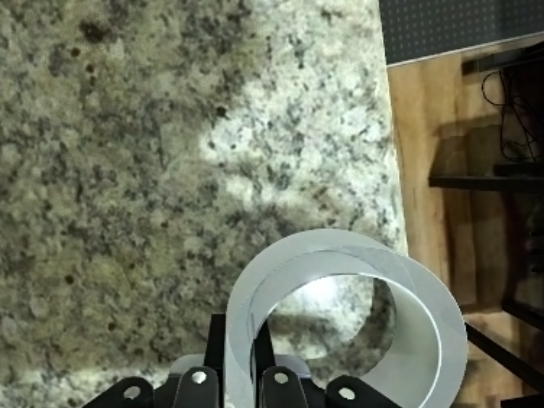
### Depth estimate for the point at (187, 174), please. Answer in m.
0.128 m.

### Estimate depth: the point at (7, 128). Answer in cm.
11.3 cm.

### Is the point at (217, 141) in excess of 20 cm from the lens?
No.

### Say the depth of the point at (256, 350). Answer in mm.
98 mm.

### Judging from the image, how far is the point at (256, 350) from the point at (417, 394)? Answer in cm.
7.6 cm.

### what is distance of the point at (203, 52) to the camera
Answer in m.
0.123 m.

